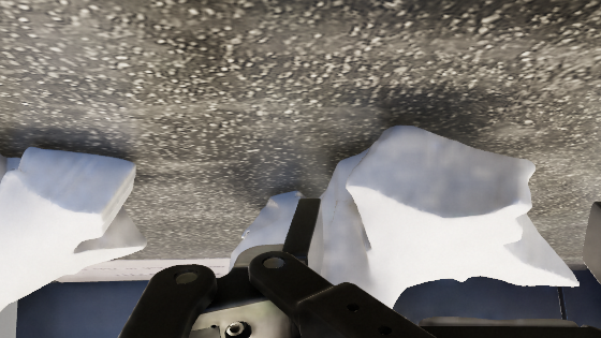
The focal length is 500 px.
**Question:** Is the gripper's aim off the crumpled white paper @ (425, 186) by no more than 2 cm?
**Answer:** Yes

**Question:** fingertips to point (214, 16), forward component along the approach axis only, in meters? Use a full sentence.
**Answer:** Ignoring sideways offset, point (214, 16) is ahead of the fingertips along the tool axis by 0.008 m.

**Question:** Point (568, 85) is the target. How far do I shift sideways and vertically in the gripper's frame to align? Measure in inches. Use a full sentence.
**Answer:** The sideways and vertical offset from the gripper's axis to point (568, 85) is 2.2 in to the right and 1.3 in up.

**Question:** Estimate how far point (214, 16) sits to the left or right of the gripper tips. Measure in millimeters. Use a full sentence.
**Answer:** Compared with the fingertips, point (214, 16) sits off to the side by 76 mm to the left.

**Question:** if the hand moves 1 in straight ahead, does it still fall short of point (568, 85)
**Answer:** Yes

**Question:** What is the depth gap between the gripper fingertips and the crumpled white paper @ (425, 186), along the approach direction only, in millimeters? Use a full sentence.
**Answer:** Looking down the gripper's axis, the fingertips are behind the crumpled white paper @ (425, 186) by 17 mm.

